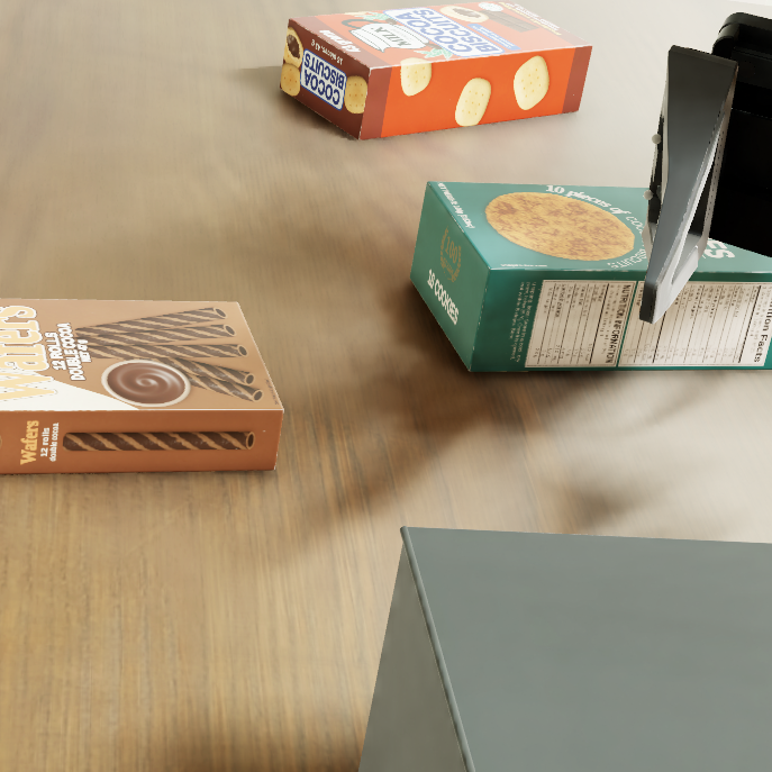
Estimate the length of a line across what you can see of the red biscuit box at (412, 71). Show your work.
Actual span ≈ 15.6 cm
Opposite edges: (279, 82), (590, 57)
Apparent span = √((590 − 279)² + (82 − 57)²) = 312 px
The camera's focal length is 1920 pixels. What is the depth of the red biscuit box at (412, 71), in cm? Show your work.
Distance from the camera = focal length × actual span ÷ apparent span = 1920 × 15.6 ÷ 312 = 96.0 cm
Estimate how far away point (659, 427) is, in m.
0.696
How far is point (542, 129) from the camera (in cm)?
94.0
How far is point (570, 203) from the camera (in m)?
0.751
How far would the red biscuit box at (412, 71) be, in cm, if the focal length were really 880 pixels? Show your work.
Distance from the camera = focal length × actual span ÷ apparent span = 880 × 15.6 ÷ 312 = 44.0 cm
